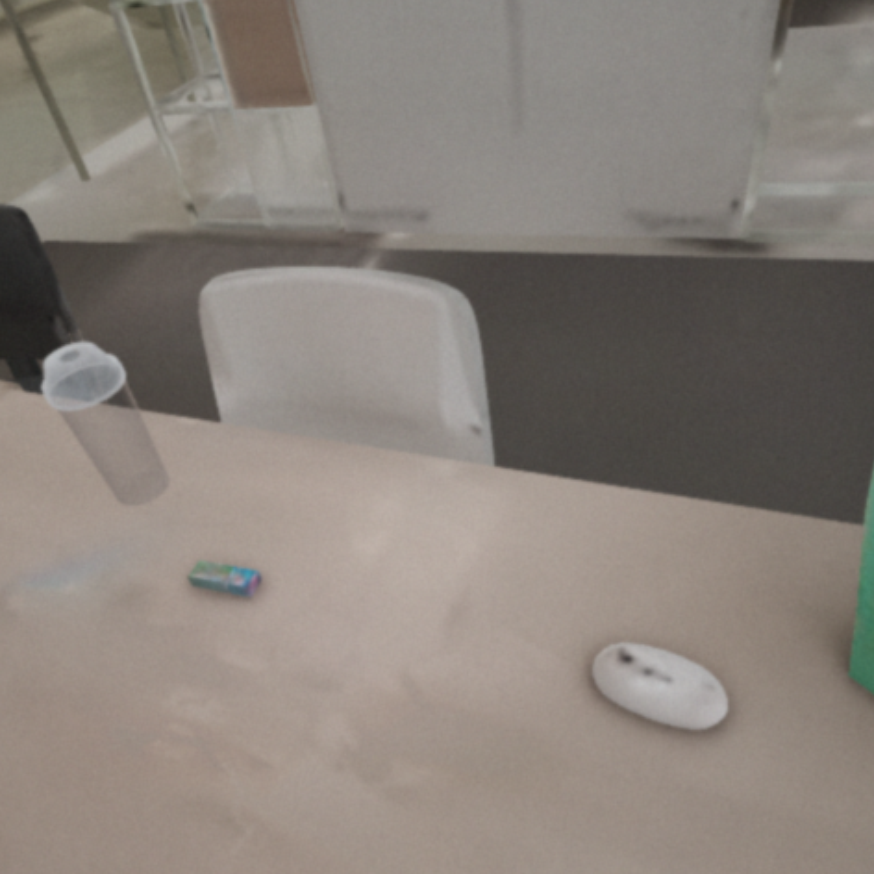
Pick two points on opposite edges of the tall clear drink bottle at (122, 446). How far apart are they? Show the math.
Actual span ≈ 7.5 cm
Edge pixels: (92, 461), (149, 434)
Span in pixels = √((149 - 92)² + (461 - 434)²) = 63 px
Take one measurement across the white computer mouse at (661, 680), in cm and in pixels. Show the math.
Actual span ≈ 6.2 cm
Edge pixels: (648, 718), (672, 653)
Span in pixels = √((672 - 648)² + (718 - 653)²) = 69 px
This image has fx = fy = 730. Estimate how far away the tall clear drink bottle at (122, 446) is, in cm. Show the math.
Distance from the camera = focal length × actual span / span in pixels = 730 × 7.5 / 63 = 86.9 cm
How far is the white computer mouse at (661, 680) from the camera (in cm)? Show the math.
Distance from the camera = focal length × actual span / span in pixels = 730 × 6.2 / 69 = 65.6 cm
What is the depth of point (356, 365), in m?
1.107
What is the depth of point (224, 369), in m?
1.169
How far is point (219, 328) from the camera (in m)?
1.125
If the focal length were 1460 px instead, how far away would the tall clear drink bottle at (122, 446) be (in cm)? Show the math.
Distance from the camera = focal length × actual span / span in pixels = 1460 × 7.5 / 63 = 173.8 cm
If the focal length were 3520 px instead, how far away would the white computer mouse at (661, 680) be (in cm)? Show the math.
Distance from the camera = focal length × actual span / span in pixels = 3520 × 6.2 / 69 = 316.3 cm
